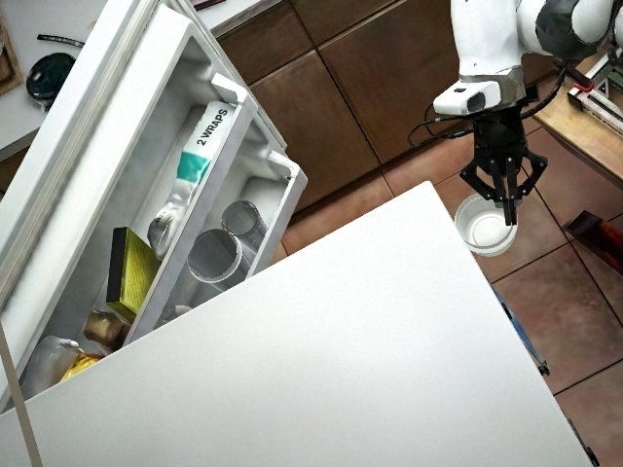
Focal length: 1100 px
the brown wooden square at x=6, y=85 camera distance: 251 centimeters
how much farther the surface at x=454, y=196 is than the surface at x=166, y=125: 142 centimeters
the surface at x=579, y=389 depth: 275 centimeters
which farther the surface at x=526, y=203 vs the surface at x=115, y=269: the surface at x=526, y=203
viewer distance to the surface at x=497, y=278: 294 centimeters
